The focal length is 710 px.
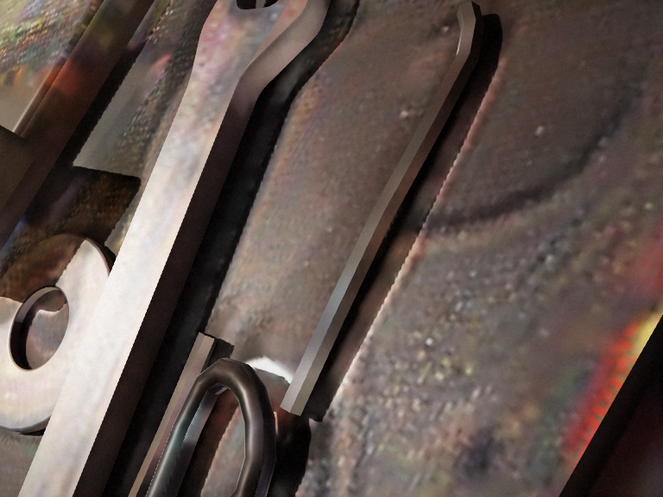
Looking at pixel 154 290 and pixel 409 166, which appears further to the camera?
pixel 154 290

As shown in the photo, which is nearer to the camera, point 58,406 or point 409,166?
point 409,166

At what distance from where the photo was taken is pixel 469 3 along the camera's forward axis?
0.719ft

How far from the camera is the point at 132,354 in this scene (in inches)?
9.18

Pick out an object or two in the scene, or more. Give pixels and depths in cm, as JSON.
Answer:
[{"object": "open spanner", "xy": [226, 50], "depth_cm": 25.8}, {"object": "shackle", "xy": [253, 411], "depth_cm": 20.3}, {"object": "long hex key", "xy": [315, 349], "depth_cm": 20.4}]

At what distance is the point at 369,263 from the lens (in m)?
0.208

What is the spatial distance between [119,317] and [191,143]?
0.065 metres

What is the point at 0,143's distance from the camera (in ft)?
0.903

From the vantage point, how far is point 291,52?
258 mm

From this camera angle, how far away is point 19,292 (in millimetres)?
292

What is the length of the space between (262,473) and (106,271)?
11.0cm

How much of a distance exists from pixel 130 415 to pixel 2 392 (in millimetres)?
71

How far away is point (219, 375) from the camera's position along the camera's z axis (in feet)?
0.706

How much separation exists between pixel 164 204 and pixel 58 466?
0.305 ft

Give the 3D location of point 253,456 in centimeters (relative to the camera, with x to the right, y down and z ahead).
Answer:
(-2.2, 5.8, 20.0)

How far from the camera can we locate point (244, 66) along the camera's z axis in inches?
9.91

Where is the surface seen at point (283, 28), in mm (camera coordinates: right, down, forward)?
(-17, -77, 250)

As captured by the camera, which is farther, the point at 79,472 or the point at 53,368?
the point at 53,368
